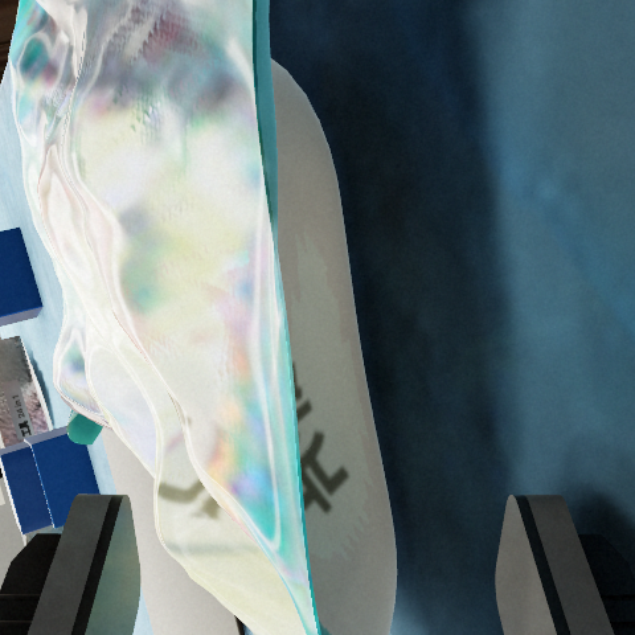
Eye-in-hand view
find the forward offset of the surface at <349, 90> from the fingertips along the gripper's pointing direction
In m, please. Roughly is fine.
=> approx. 0.07 m
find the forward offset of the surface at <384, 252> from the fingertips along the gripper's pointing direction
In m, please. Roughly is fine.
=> approx. 0.05 m
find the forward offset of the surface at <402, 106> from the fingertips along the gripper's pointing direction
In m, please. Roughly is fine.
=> approx. 0.05 m
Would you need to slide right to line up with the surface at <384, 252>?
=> yes
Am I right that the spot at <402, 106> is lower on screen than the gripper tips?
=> no
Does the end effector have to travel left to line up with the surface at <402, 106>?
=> no
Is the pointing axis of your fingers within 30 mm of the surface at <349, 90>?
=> no
